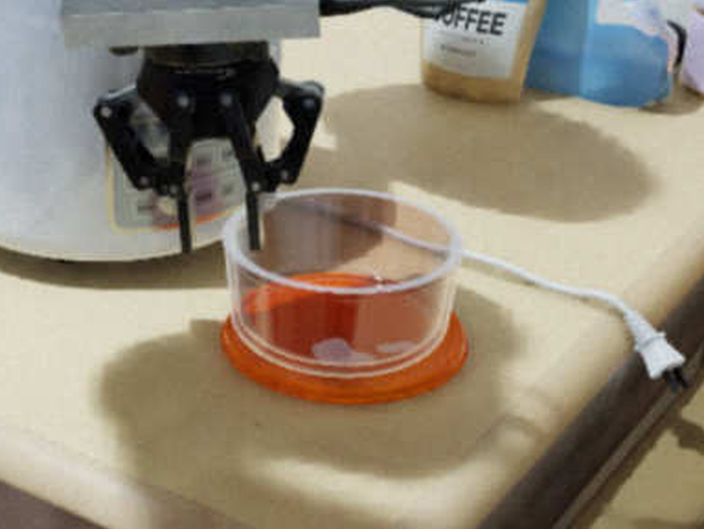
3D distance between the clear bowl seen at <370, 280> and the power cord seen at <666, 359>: 202 mm
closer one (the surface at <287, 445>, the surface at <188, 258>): the surface at <287, 445>
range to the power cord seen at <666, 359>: 936 mm
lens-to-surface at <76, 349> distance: 887 mm
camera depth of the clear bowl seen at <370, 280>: 962 mm
